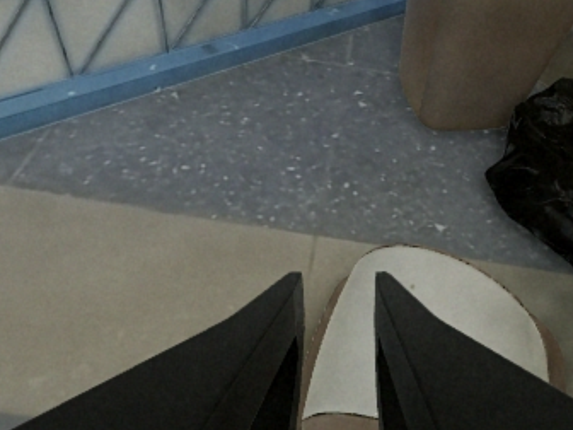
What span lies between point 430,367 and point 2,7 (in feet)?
1.923

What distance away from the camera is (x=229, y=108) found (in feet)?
2.053

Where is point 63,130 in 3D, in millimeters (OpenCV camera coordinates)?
(-228, -88, 588)

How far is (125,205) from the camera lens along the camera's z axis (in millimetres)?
521

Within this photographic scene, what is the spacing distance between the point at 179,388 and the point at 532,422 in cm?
3.5

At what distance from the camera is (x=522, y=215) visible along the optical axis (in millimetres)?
507

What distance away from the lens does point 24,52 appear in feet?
1.861

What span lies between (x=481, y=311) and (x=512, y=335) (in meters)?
0.031

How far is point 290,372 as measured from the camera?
0.324 feet

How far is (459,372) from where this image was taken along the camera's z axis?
0.055 metres

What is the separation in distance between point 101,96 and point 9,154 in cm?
11.0

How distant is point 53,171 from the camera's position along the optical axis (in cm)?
54.7

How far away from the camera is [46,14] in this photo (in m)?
0.555

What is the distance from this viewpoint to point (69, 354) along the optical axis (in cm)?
41.9

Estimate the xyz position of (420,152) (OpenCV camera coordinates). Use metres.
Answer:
(0.161, -0.072, 0.589)

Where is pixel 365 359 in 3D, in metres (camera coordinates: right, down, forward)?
(0.053, 0.092, 0.318)
